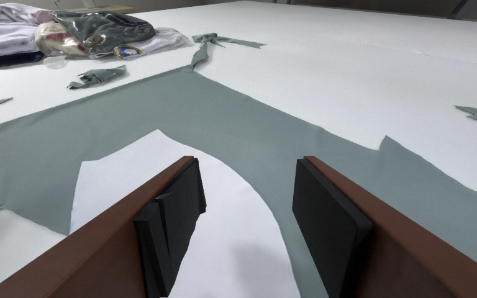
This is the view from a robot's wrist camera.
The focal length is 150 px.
What lateral offset separates the point at (458, 234) from the gripper's fingertips? [centimeters] No need to be exact.
right 22
What lateral offset separates the point at (266, 221) from the gripper's fingertips? [centimeters] No need to be exact.
right 2
What lateral offset separates the point at (420, 195) from the gripper's fingertips? [centimeters] No need to be exact.
right 21
